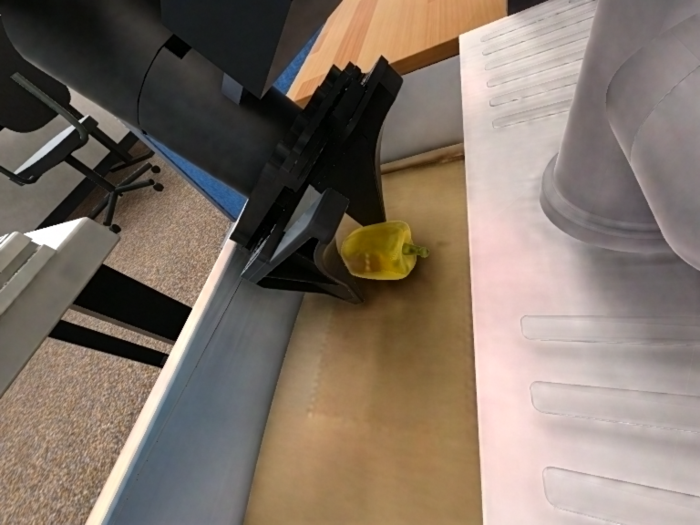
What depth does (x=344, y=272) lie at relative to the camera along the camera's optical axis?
0.17m

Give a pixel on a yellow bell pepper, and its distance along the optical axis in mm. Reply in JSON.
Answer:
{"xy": [389, 252], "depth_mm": 191}

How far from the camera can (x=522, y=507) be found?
0.06 metres

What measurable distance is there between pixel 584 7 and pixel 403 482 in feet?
0.92

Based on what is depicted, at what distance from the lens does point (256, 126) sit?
0.406 feet

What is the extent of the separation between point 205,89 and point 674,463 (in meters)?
0.18

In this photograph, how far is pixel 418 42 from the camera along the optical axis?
0.22 metres

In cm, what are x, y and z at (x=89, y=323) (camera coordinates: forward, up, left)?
(127.3, -27.8, 119.5)

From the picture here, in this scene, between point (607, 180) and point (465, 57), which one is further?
point (465, 57)

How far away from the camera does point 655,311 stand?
2.81 inches

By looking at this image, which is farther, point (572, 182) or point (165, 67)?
point (165, 67)

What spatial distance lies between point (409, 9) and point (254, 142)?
0.834 feet

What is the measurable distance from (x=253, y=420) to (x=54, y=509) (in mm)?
1130

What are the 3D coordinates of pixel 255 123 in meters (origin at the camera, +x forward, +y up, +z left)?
(0.124, 0.062, 0.042)

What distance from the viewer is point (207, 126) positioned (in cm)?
12.0

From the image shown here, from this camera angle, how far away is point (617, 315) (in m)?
0.07

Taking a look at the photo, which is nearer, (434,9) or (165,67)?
(165,67)

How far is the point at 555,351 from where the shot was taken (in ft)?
0.25
